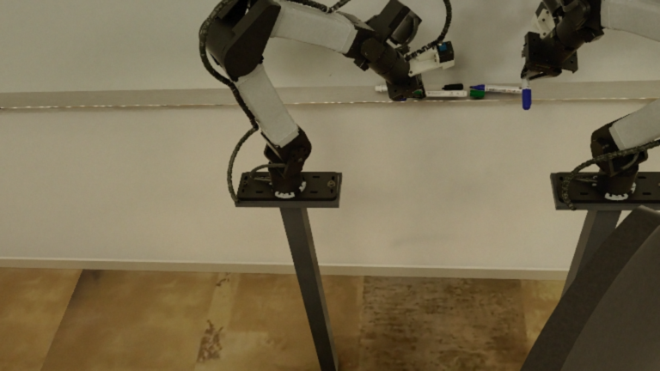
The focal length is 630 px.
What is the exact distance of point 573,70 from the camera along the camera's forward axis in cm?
116.6

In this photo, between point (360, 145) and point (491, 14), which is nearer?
point (491, 14)

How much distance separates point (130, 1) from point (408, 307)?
1224mm

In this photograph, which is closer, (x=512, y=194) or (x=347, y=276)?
(x=512, y=194)

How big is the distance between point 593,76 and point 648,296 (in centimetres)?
69.3

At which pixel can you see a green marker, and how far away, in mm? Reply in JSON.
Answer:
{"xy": [429, 93], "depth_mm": 1403}

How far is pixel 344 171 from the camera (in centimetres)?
172.9

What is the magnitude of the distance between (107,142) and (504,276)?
1.275 metres

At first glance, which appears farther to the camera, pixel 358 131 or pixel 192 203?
pixel 192 203

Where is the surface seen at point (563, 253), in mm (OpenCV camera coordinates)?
(710, 208, 1916)

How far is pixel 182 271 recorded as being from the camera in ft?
7.165

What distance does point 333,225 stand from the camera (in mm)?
1919

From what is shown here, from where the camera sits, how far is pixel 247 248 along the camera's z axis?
2057mm

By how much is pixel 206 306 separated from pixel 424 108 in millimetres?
1027

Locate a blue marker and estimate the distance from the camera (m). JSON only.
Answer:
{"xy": [493, 88], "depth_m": 1.392}

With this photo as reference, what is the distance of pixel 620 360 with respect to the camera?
0.798 meters

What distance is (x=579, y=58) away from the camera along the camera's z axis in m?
1.343

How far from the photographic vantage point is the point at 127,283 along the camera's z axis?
7.135 ft

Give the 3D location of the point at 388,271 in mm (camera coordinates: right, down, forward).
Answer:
(193, 283, 2065)
